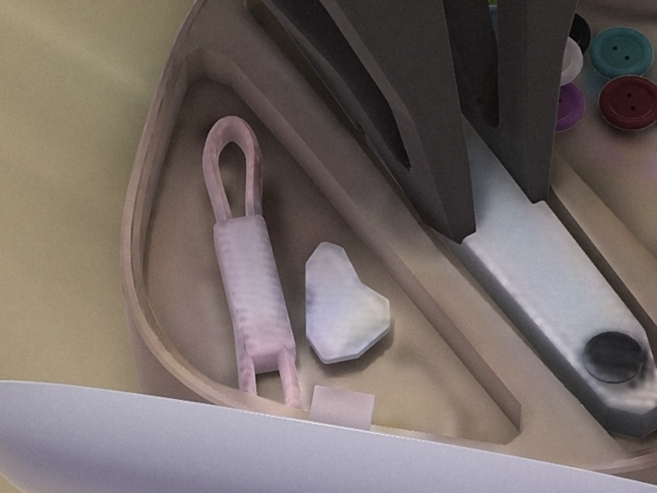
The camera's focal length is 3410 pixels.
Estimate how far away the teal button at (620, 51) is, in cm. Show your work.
True size ≈ 1.1 cm
Edge pixels: (588, 57), (652, 47)
Size in pixels = √((652 - 588)² + (57 - 47)²) = 65 px
Distance from the camera = focal length × true size / size in pixels = 3410 × 1.1 / 65 = 57.7 cm
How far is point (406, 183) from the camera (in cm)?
58.2
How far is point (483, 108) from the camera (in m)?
0.582
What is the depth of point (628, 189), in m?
0.591
